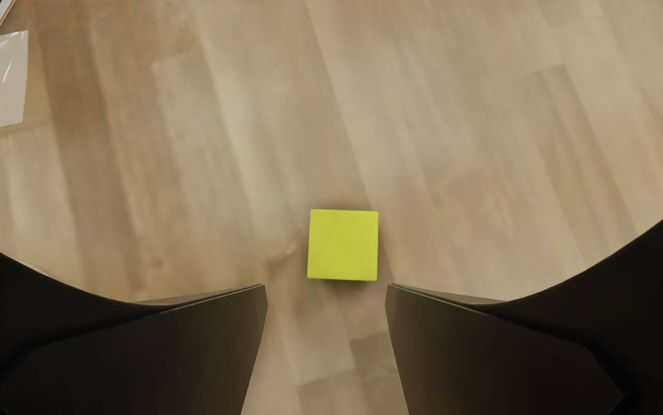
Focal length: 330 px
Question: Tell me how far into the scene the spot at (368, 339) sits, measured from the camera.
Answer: approximately 14.0 cm

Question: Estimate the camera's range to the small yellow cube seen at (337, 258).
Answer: approximately 12.0 cm

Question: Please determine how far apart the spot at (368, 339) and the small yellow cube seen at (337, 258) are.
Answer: approximately 4.5 cm

